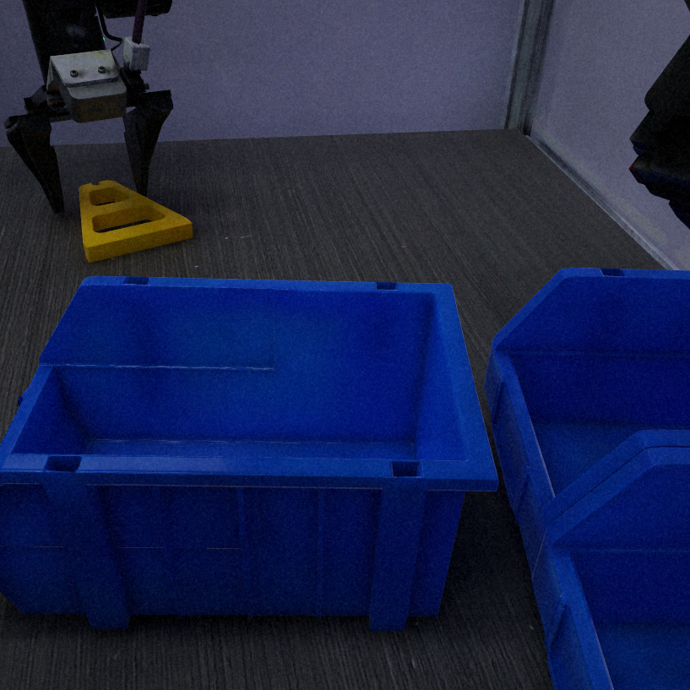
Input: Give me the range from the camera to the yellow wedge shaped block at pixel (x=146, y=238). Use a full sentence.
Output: Along the camera's viewing axis, the yellow wedge shaped block at pixel (x=146, y=238) is 66 centimetres out.
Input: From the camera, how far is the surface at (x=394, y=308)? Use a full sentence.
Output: Measured from the camera, the surface at (x=394, y=308) is 42 centimetres away.
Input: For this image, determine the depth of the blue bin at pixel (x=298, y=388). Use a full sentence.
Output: Looking through the camera, the blue bin at pixel (x=298, y=388) is about 45 centimetres away.
